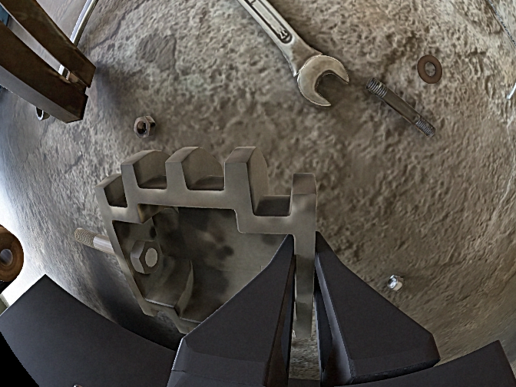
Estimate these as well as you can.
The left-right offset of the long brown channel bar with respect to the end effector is 18 centimetres to the left.
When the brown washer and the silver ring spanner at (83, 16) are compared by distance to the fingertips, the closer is the brown washer.
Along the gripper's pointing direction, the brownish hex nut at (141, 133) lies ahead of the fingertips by 7 centimetres.
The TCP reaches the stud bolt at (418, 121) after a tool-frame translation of 8 centimetres to the right, 4 centimetres up and 7 centimetres forward.
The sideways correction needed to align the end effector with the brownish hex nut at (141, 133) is 13 centimetres to the left.
